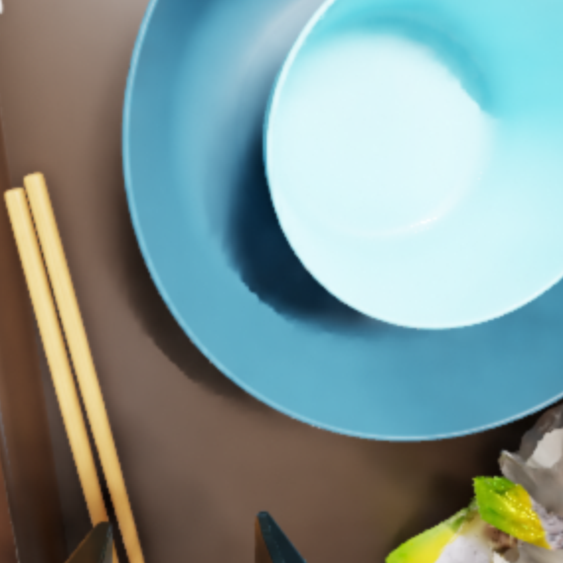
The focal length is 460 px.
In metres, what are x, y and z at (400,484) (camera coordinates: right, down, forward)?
(0.048, 0.085, 0.263)

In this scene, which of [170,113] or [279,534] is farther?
[170,113]

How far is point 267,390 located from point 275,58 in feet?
0.385

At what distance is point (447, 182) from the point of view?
0.659 feet

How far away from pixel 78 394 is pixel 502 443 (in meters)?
0.200

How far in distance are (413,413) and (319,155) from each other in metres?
0.097

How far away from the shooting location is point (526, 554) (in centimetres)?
25.9

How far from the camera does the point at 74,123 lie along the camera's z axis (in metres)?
0.151

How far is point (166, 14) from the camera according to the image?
115 millimetres

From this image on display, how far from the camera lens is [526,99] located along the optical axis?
0.179 metres

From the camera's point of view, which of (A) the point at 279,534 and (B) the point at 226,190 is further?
(B) the point at 226,190

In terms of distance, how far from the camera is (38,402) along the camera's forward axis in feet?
0.624

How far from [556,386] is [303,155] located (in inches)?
4.60

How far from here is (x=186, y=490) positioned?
0.230m

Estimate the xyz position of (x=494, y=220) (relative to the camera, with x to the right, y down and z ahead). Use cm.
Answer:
(7.7, -2.8, 19.3)

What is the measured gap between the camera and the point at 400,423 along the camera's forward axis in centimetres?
18.6
